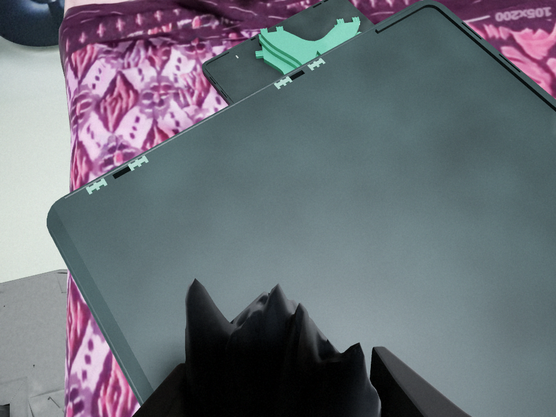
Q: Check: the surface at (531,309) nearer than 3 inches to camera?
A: no
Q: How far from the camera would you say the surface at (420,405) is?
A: The camera is separated from the surface at (420,405) by 3.1 inches.
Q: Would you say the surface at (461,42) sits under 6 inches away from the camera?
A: no
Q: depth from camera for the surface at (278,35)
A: From where the picture was taken, the surface at (278,35) is about 22.4 inches away.
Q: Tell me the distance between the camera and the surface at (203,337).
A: The picture puts the surface at (203,337) at a depth of 3.2 inches.
